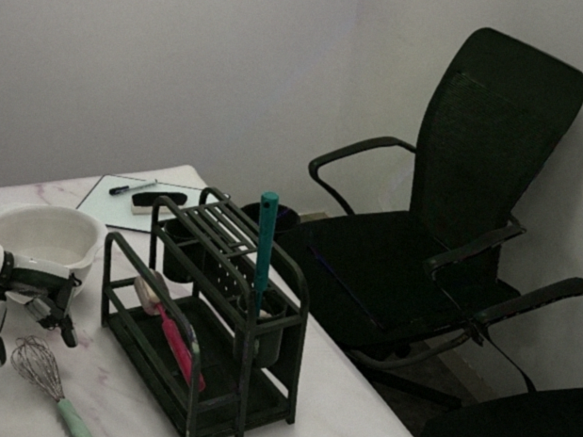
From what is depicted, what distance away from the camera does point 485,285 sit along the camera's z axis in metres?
2.237

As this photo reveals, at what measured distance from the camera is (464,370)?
8.454 ft

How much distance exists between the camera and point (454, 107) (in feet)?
7.436

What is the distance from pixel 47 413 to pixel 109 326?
21.0 cm

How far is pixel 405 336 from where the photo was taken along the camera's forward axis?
201.8 centimetres

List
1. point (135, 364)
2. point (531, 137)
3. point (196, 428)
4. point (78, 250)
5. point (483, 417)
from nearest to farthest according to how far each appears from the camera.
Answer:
point (196, 428) < point (135, 364) < point (78, 250) < point (483, 417) < point (531, 137)

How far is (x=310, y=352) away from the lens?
1494mm

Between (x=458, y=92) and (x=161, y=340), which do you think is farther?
(x=458, y=92)

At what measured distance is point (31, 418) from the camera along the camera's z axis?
1.279 m

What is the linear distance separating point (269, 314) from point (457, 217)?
1.117 metres

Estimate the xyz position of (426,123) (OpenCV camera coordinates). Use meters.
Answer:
(0.364, -0.256, 2.336)

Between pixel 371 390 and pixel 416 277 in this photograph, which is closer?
pixel 371 390

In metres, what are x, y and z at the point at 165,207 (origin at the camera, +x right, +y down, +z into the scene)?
(-0.267, -0.023, 1.836)

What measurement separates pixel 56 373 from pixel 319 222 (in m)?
1.220

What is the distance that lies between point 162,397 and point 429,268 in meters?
0.761

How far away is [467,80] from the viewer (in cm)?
225.6

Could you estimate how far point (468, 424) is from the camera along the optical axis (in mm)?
1764
